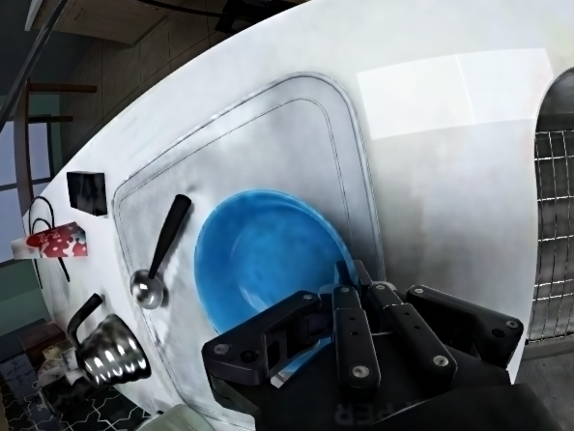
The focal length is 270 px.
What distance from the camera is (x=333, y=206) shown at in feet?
0.65

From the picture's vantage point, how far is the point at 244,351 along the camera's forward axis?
0.08 metres

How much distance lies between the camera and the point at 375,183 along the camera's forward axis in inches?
7.18

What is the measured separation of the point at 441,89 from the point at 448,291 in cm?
14.2

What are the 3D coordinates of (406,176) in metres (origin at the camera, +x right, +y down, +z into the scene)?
(0.081, -0.027, 0.171)

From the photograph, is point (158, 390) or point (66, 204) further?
point (66, 204)

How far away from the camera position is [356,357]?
2.80 inches

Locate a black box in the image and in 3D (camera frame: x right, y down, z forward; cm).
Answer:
(90, 192), at (-29.8, -3.6, 33.9)

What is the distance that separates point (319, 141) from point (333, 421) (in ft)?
0.57

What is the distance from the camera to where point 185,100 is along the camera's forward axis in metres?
0.25

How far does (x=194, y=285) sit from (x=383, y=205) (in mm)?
218

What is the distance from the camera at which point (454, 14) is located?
0.421ft

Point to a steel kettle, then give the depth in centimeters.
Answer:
[123,360], 38.0 centimeters

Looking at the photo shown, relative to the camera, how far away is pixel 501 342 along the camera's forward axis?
2.73 inches

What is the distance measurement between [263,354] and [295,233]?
0.11m

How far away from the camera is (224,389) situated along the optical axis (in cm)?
7.8

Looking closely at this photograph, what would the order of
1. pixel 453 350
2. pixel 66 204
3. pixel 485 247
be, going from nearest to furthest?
1. pixel 453 350
2. pixel 485 247
3. pixel 66 204

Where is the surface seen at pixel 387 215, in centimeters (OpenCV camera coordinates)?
(7.1, -0.1, 18.2)

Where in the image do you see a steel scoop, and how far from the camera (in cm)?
(145, 279), 29.1 cm

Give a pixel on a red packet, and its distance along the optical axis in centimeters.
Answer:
(69, 236), 39.9 centimeters

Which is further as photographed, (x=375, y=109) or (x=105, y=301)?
(x=105, y=301)
